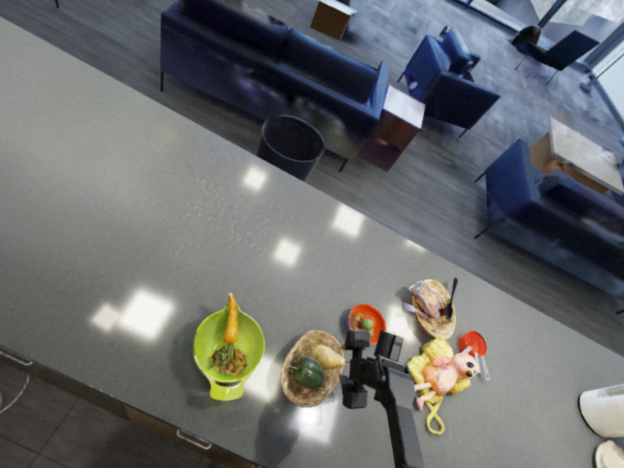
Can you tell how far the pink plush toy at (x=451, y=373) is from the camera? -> 110 centimeters
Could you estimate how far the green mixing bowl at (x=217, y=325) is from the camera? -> 100 centimeters
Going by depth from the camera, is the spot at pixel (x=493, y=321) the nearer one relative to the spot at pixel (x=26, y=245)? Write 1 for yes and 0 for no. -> 0
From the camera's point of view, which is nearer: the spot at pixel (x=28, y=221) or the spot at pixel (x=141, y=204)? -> The spot at pixel (x=28, y=221)
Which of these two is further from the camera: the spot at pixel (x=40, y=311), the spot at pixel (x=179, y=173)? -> The spot at pixel (x=179, y=173)
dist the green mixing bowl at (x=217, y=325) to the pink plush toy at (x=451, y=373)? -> 73 centimeters
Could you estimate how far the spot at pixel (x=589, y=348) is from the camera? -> 154 centimeters
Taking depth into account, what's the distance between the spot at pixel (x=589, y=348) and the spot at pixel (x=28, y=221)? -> 214 centimeters
